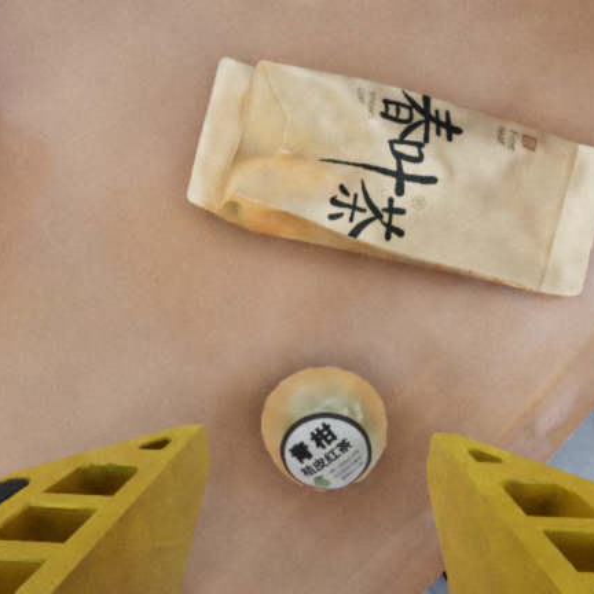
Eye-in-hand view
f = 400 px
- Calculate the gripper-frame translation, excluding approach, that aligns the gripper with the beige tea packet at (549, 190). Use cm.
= right: 7.5, up: 4.7
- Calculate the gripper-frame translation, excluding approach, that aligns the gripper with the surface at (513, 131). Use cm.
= right: 6.1, up: 6.5
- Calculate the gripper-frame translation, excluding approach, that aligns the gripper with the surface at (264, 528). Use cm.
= left: 1.7, down: 5.6
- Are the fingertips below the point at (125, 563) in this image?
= no
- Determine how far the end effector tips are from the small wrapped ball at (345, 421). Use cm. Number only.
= 1.3
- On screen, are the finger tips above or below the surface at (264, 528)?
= above
